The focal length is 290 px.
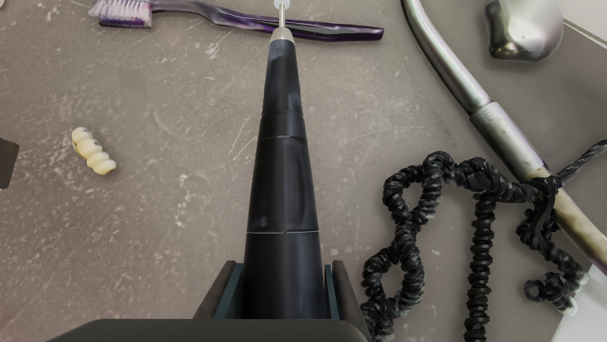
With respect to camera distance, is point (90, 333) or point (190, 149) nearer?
point (90, 333)

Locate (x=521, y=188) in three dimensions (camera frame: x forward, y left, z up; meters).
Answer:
(0.147, -0.112, -0.009)

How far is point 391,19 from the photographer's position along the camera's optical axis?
0.199 meters

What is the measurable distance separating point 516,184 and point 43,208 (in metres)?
0.267

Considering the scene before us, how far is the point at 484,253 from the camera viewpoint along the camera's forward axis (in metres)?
0.151

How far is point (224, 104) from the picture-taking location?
0.606 ft

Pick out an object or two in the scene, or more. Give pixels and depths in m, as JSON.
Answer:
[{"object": "silver rotary handpiece", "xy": [458, 83], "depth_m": 0.175}, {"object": "black coiled cord", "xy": [577, 277], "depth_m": 0.149}, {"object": "beige dental bridge", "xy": [85, 138], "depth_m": 0.170}, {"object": "black rotary handpiece", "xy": [271, 224], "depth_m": 0.090}]

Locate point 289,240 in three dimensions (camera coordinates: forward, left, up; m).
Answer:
(0.089, 0.004, -0.021)

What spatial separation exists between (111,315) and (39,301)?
42 mm

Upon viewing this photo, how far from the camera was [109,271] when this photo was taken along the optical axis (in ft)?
0.531

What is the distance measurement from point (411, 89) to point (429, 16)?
0.059 metres

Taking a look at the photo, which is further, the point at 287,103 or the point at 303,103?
the point at 303,103

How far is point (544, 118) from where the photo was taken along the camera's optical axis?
0.600ft

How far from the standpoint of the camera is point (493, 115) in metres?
0.166

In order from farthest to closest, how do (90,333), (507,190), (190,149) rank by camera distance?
1. (190,149)
2. (507,190)
3. (90,333)

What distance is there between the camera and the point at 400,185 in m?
0.155

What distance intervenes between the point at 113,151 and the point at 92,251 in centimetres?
6.0

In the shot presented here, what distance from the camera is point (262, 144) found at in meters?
0.100
